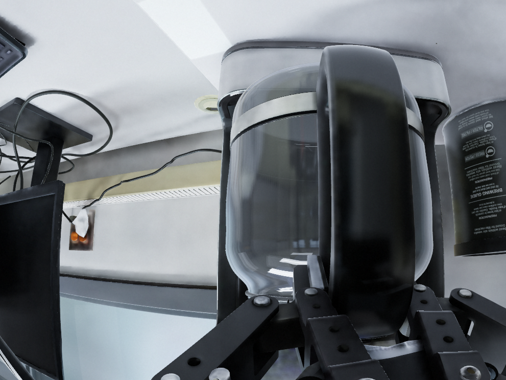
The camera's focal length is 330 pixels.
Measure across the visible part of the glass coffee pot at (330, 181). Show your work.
Real size ≈ 12.8 cm
Opposite edges: (226, 192), (431, 195)
Size in the image = √((431 − 226)² + (195 − 192)²) = 205 px
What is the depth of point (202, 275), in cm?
69.5
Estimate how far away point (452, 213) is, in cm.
47.3
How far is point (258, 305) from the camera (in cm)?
11.3
